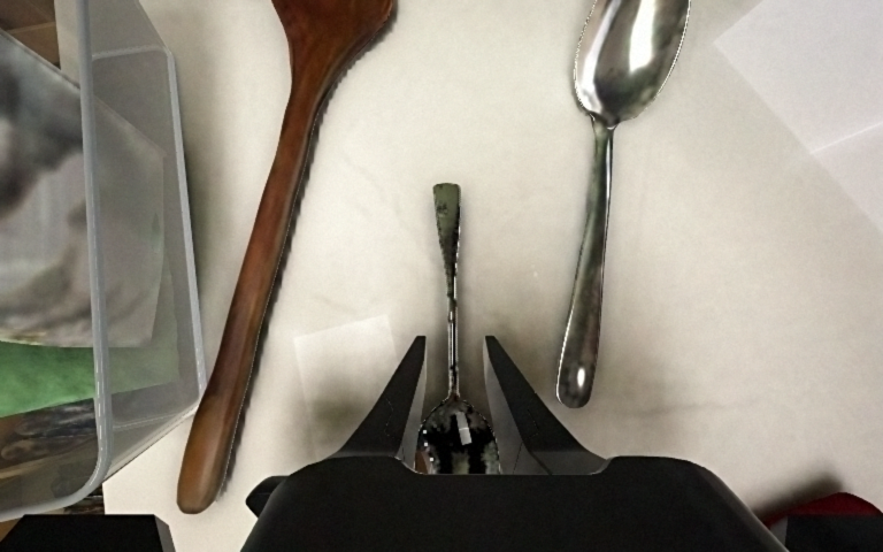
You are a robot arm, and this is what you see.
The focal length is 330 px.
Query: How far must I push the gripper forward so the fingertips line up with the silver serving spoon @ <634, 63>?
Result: The approach depth from the fingertips to the silver serving spoon @ <634, 63> is about 13 cm.
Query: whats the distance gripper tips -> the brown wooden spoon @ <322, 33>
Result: The brown wooden spoon @ <322, 33> sits 19 cm from the gripper's fingertips.
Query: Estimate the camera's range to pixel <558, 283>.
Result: The distance from the camera to pixel <558, 283> is 18 cm.
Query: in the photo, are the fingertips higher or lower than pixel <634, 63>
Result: The fingertips are lower in the photo.
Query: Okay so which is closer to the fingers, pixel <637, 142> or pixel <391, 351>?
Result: From the fingertips, the nearer of pixel <637, 142> and pixel <391, 351> is pixel <391, 351>.
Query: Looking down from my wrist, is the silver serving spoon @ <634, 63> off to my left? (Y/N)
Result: N
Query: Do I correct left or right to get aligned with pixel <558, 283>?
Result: From the hand's current position, pixel <558, 283> is to the right.
